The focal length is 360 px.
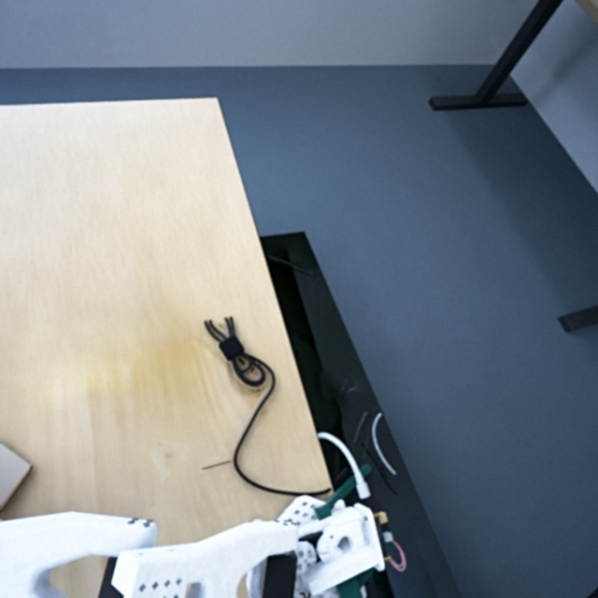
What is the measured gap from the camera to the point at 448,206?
1.683 meters

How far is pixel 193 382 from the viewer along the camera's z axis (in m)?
0.431

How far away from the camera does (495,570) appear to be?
1.081 meters

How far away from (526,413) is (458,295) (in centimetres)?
49.0

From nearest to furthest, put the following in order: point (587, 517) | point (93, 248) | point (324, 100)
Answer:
point (93, 248) → point (587, 517) → point (324, 100)

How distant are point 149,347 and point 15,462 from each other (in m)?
0.165

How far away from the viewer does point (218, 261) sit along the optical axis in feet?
1.656

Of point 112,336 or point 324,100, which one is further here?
point 324,100

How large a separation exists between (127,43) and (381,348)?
1683mm

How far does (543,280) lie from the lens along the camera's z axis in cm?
160.0

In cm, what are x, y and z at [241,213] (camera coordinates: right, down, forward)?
(-8.6, -12.8, 54.6)

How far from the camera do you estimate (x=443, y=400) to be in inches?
50.23

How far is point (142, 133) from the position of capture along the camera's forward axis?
1.884 ft

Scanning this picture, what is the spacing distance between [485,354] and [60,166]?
142.1 centimetres

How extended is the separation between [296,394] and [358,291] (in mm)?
989

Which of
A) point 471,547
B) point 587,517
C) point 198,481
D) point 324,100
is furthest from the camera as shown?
point 324,100

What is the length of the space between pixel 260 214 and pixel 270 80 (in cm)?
82.9

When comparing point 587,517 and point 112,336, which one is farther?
point 587,517

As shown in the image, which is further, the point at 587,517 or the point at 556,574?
the point at 587,517

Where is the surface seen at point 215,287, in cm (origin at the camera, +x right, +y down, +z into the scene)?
(-11.2, -1.6, 48.8)

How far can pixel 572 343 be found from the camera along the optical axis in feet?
4.876

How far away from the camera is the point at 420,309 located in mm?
1416

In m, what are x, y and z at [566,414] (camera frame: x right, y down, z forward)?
(0.991, 0.427, 1.345)
